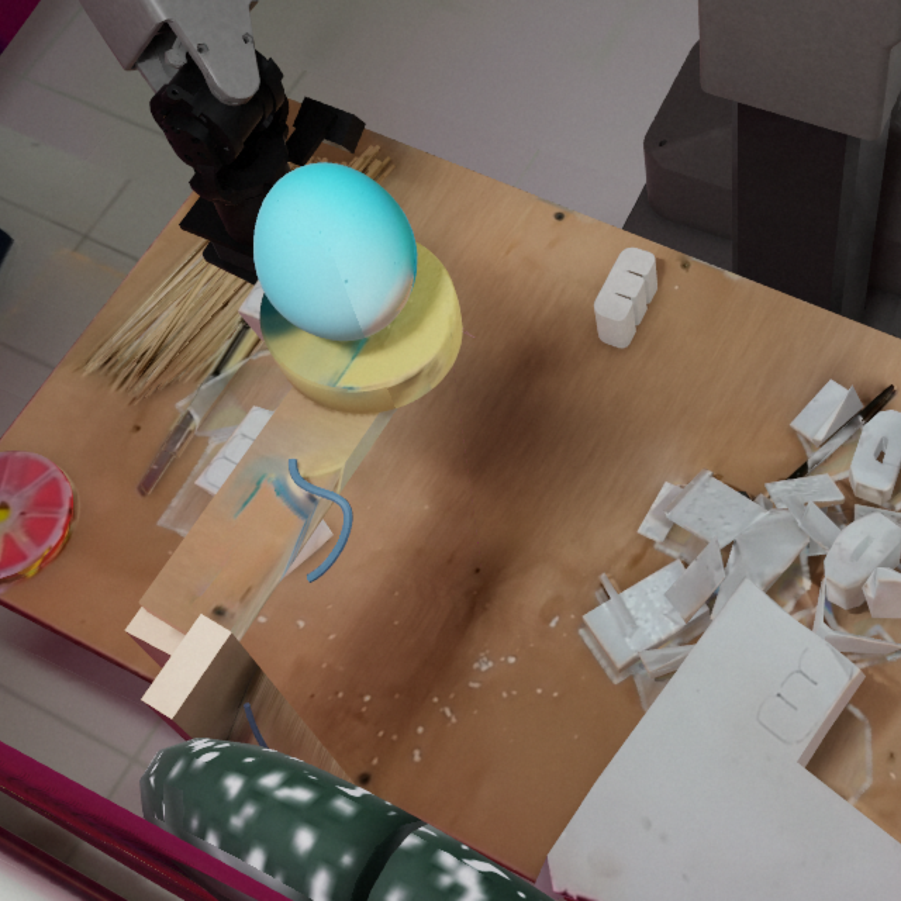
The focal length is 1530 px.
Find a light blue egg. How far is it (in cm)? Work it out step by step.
Position in the image: (342, 234)
Opposite edges: (271, 190), (396, 315)
Size in the image = sqrt((396 - 271)^2 + (315 - 190)^2) = 177 px
True size ≈ 8.7 cm
Depth = focal length * true size / size in the image = 1530 * 8.7 / 177 = 75.2 cm
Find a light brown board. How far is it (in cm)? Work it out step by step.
Position in the image: (256, 500)
Opposite edges: (181, 632), (336, 411)
Size in the image = sqrt((336 - 181)^2 + (632 - 411)^2) = 270 px
True size ≈ 14.4 cm
Depth = focal length * true size / size in the image = 1530 * 14.4 / 270 = 81.6 cm
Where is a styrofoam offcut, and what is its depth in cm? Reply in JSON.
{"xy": [821, 542], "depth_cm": 111.7}
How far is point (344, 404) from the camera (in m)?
0.820
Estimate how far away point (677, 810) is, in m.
1.018
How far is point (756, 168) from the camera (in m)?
1.429
